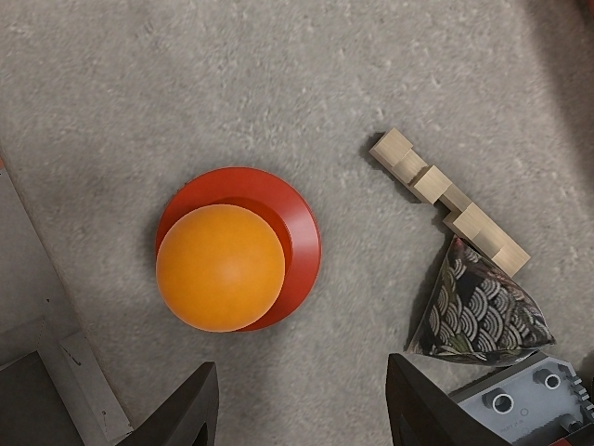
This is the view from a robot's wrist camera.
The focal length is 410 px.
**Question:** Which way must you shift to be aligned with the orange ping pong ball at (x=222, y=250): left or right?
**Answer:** left

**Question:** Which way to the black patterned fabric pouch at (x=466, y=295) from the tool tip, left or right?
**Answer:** right

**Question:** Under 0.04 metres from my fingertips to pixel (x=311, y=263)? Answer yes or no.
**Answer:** no

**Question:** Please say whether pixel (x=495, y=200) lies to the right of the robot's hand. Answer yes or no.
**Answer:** yes

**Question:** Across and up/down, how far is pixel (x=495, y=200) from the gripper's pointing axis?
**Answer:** 85 millimetres to the right / 19 millimetres up

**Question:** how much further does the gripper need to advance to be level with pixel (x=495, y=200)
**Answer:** around 82 millimetres

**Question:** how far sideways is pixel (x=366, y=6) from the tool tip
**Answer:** 28 millimetres to the right

